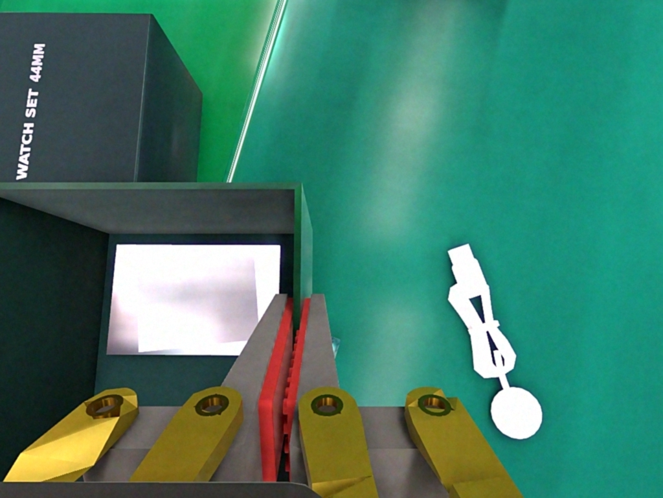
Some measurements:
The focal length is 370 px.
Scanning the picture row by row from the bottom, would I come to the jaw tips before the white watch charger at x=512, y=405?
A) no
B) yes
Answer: A)
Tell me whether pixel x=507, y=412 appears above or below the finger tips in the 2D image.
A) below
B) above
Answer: A)
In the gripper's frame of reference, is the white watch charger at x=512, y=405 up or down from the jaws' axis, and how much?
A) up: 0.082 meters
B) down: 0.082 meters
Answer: B)
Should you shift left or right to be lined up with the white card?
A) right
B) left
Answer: B)
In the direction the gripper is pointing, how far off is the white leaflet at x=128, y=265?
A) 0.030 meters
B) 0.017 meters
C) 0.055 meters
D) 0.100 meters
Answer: C)
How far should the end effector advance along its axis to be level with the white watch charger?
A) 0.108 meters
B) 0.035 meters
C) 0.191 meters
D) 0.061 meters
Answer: D)
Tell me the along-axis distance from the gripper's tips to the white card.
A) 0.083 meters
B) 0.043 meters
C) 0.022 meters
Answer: B)
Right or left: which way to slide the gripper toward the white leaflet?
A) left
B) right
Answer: A)
